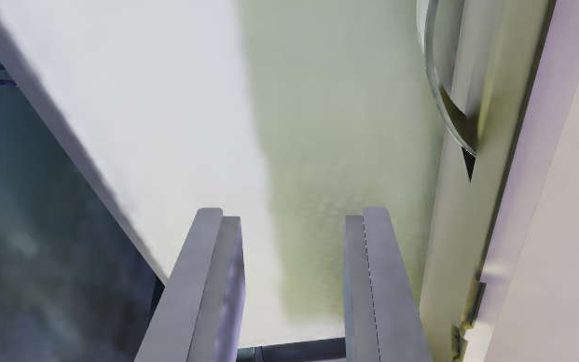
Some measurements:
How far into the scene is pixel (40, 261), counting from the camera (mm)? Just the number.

838

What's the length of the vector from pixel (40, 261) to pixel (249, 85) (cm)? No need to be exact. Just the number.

70

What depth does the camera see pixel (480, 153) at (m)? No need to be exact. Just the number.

0.18

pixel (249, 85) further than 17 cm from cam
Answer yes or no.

Yes

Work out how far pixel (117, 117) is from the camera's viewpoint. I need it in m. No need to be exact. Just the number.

0.24

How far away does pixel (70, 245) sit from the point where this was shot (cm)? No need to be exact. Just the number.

92

